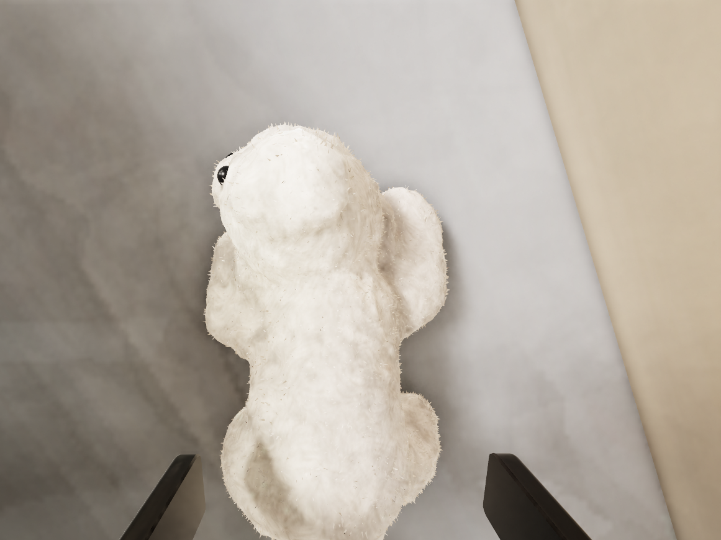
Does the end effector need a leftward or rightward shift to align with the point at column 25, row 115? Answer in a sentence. Relative to the end effector, the point at column 25, row 115 falls on the left.
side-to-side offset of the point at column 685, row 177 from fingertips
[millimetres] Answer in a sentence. Compared with the fingertips, the point at column 685, row 177 sits off to the side by 131 mm right.
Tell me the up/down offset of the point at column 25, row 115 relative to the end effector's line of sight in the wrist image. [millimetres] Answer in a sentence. In the tool frame, the up-or-down offset from the tool line to the point at column 25, row 115 is 134 mm up.
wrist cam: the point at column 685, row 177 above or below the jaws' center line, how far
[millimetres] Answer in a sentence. In the eye-in-hand camera, the up/down gap between the gripper's aim and the point at column 685, row 177 is 96 mm up.
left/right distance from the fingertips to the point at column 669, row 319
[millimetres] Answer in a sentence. The lateral offset of the point at column 669, row 319 from the gripper fingertips is 160 mm right.
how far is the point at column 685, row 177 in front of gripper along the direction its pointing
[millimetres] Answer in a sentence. Counting only the direction the gripper points, the point at column 685, row 177 is ahead of the jaw tips by 26 mm.
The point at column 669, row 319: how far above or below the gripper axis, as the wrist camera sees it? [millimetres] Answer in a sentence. According to the wrist camera, the point at column 669, row 319 sits relative to the claw's center line at 35 mm up.
